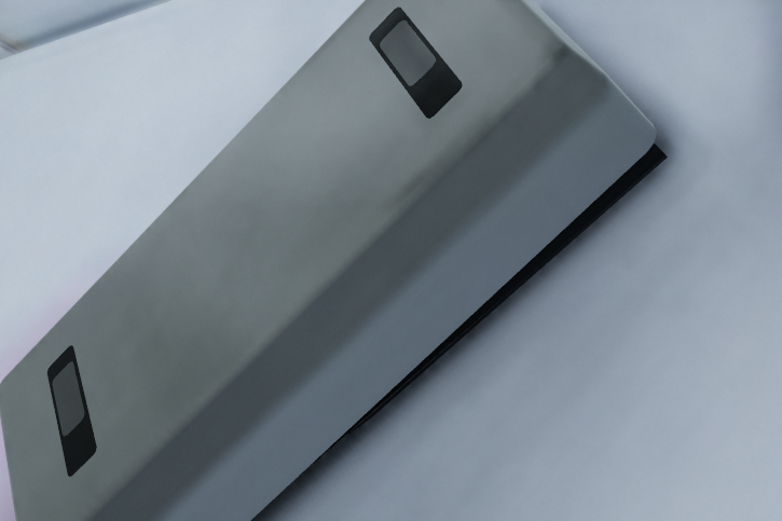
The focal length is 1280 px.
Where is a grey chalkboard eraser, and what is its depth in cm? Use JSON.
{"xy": [268, 268], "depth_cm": 18.2}
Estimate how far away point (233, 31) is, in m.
0.274
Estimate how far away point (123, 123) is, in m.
0.290
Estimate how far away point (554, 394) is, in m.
0.168
